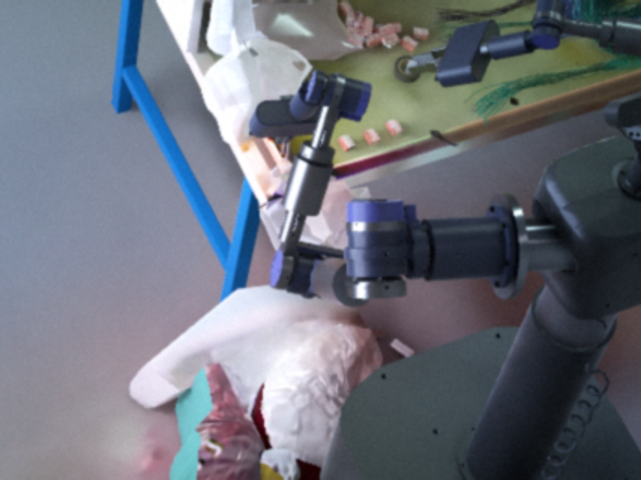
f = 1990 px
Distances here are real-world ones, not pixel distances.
1. For the log: distance between pixel (272,339) and pixel (296,402)?
0.6 ft.
2. Would pixel (566,479) be more than 20 ft from the camera in this shot?
No.
3. Given 30 ft, is pixel (272,365) nearer the camera than that?
Yes.
4. Is pixel (299,218) more remote from the camera than pixel (296,402)?
No.
5. Find the depth of pixel (272,339).
14.7 ft.
6. Pixel (560,14) — depth?
12.9 ft.
7. Has pixel (219,447) got more than 10 ft of space between it and the camera?
Yes.
